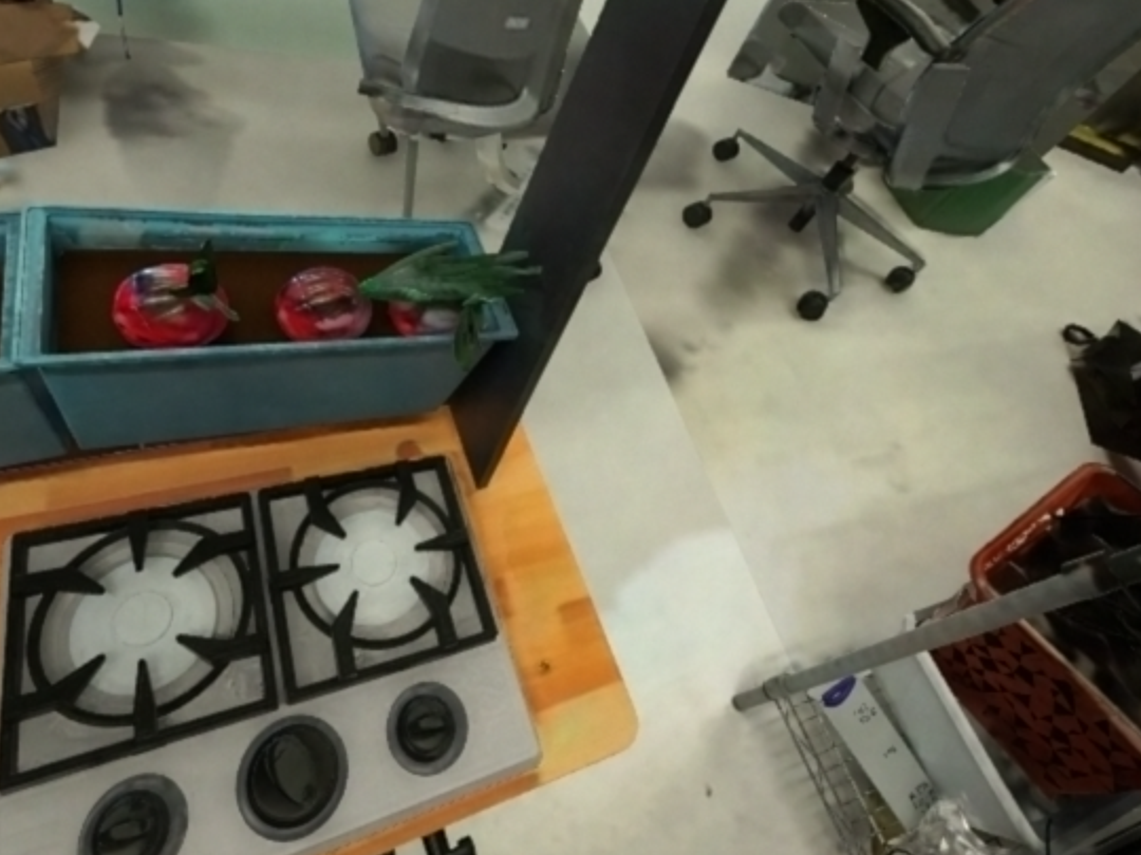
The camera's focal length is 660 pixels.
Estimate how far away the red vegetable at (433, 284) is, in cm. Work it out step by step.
True size ~ 14.5 cm
Opposite edges: (276, 315), (529, 266)
Apparent size = sqrt((529 - 276)**2 + (315 - 266)**2) = 258 px
Depth = focal length * true size / apparent size = 660 * 14.5 / 258 = 37.1 cm
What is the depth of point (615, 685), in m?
0.469
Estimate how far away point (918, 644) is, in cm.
75.6
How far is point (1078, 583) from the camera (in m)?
0.603
